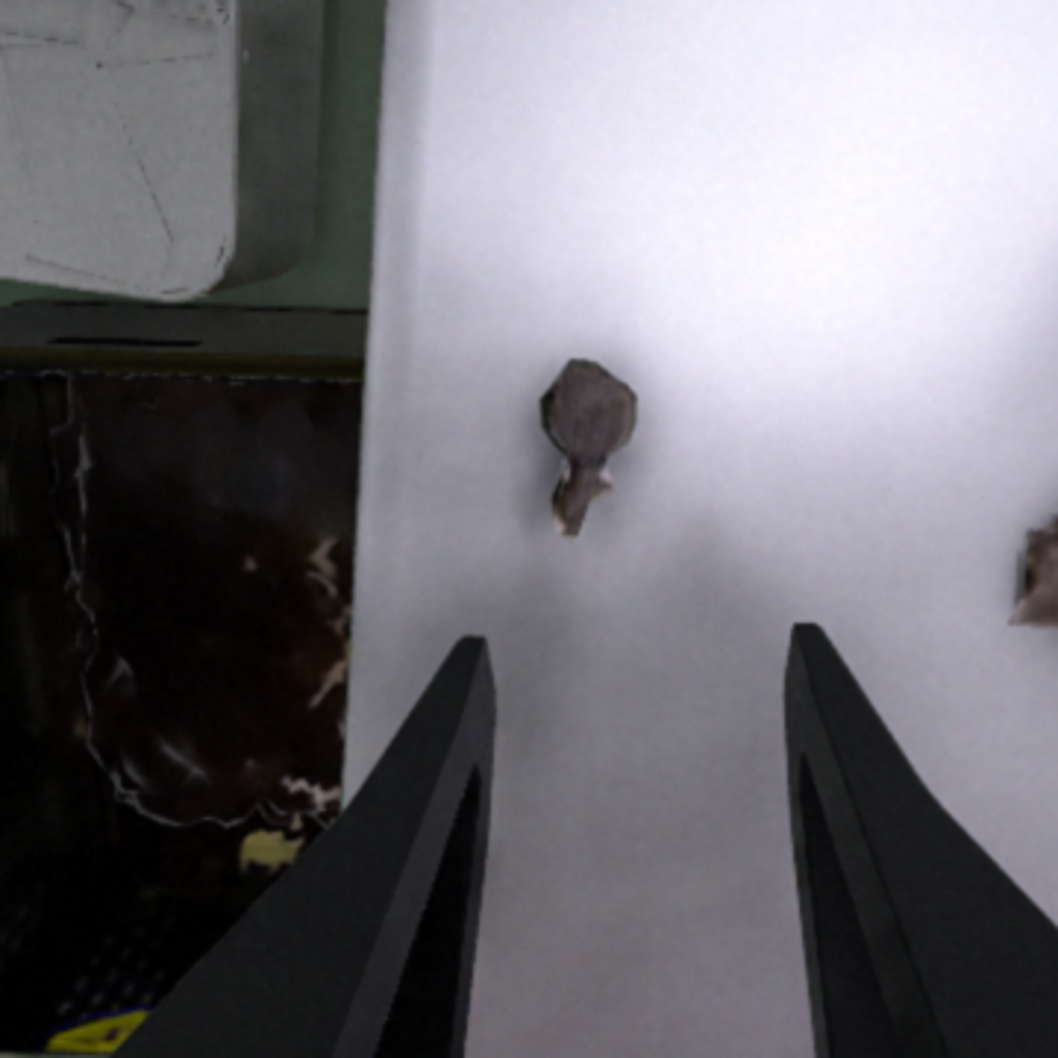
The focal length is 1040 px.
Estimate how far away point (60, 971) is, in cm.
95.2
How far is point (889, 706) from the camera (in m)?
0.192
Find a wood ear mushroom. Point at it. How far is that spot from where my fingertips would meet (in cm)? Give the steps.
Where the fingertips would meet: at (638, 661), depth ~ 13.1 cm
Wood ear mushroom: at (598, 401), depth ~ 16.7 cm
Ahead = object depth - fingertip depth = 16.7 - 13.1 = 3.6 cm
Right of the fingertips ~ -0.7 cm
Down from the fingertips ~ -3.7 cm
Straight-line distance = sqrt(ahead**2 + right**2 + down**2) = sqrt(3.6**2 + (-0.7)**2 + (-3.7)**2) = 5.2 cm
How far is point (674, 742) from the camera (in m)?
0.193
